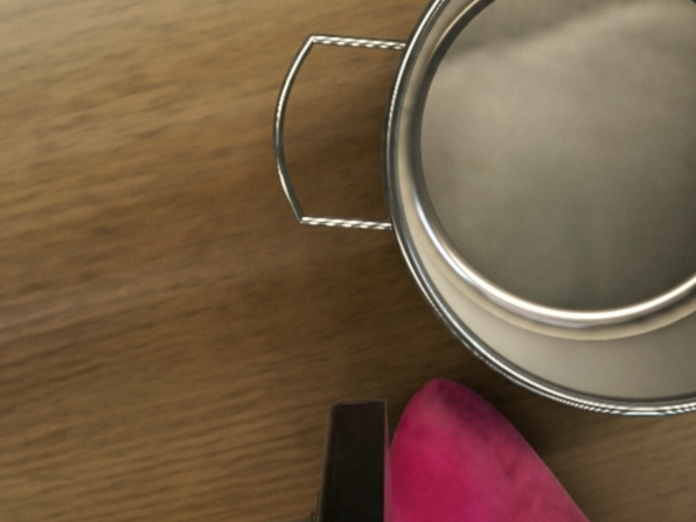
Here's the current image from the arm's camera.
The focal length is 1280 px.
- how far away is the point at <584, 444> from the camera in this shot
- around 29.9 centimetres
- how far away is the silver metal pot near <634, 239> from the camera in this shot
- around 29.2 centimetres
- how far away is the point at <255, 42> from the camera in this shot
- around 28.9 centimetres
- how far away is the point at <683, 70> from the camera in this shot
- around 28.7 centimetres
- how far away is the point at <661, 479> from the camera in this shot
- around 30.0 centimetres
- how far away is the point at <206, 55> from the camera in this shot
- around 29.0 centimetres
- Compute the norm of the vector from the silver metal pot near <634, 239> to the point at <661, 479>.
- around 5.8 centimetres
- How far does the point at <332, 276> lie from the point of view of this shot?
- around 29.6 centimetres
